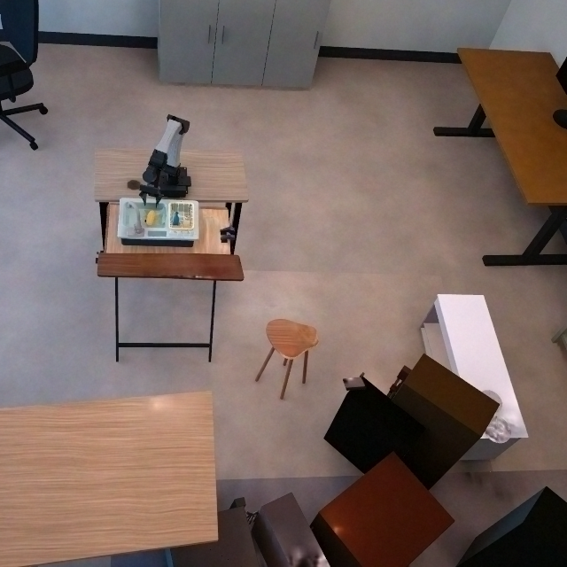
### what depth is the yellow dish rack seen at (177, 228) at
3.46 metres

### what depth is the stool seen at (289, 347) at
3.53 metres

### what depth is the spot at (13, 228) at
4.27 metres

